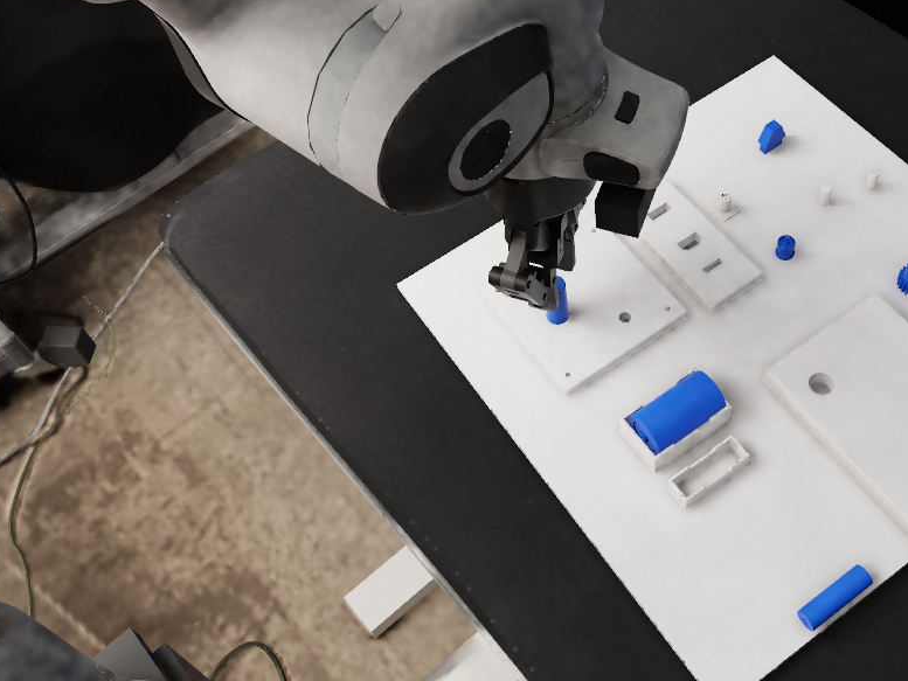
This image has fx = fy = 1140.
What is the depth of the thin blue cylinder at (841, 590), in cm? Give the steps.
Real size ≈ 5.1 cm
Opposite edges: (802, 623), (866, 571)
Apparent size = √((866 - 802)² + (623 - 571)²) = 82 px
Distance from the camera = focal length × real size / apparent size = 1140 × 5.1 / 82 = 70.9 cm
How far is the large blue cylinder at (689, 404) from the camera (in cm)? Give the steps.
Real size ≈ 6.3 cm
Opposite edges: (640, 438), (717, 385)
Apparent size = √((717 - 640)² + (438 - 385)²) = 93 px
Distance from the camera = focal length × real size / apparent size = 1140 × 6.3 / 93 = 77.2 cm
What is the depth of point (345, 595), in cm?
156.2
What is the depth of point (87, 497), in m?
1.688
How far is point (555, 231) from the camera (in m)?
0.712
